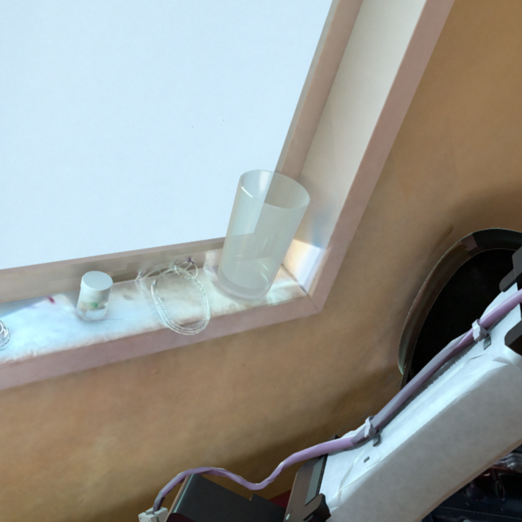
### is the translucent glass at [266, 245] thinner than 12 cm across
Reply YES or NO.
YES.

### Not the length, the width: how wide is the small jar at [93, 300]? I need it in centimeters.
The estimated width of the small jar at [93, 300] is 2.5 cm.

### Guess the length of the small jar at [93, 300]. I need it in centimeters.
The longest measurement of the small jar at [93, 300] is around 4.2 cm.

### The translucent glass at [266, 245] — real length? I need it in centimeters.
Judging from the image, the translucent glass at [266, 245] is about 12.7 cm long.

